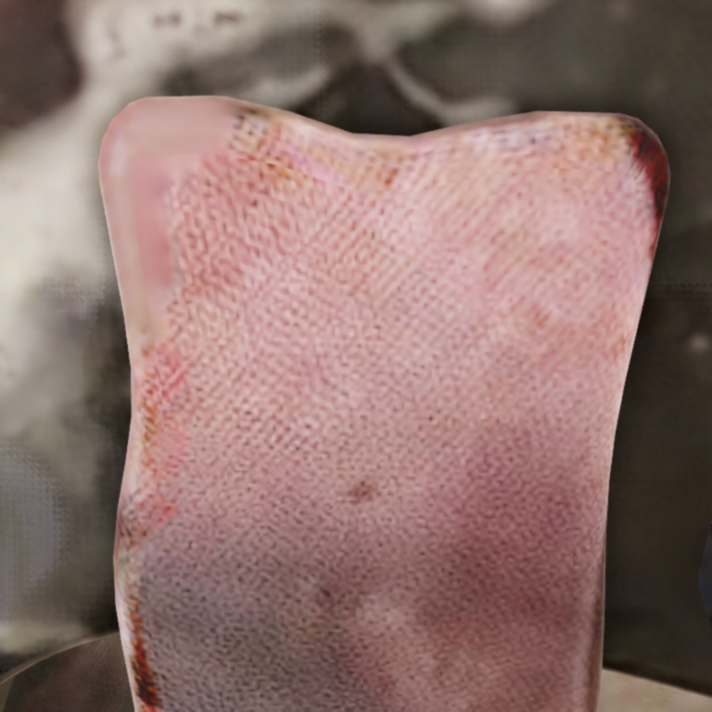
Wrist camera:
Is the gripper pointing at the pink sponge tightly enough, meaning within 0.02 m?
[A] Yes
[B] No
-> A
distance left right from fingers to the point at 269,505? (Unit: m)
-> left by 0.008 m
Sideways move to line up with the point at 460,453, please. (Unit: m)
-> right by 0.017 m
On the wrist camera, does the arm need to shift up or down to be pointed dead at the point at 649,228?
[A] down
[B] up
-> B
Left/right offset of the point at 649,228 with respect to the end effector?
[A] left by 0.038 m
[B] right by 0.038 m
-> B
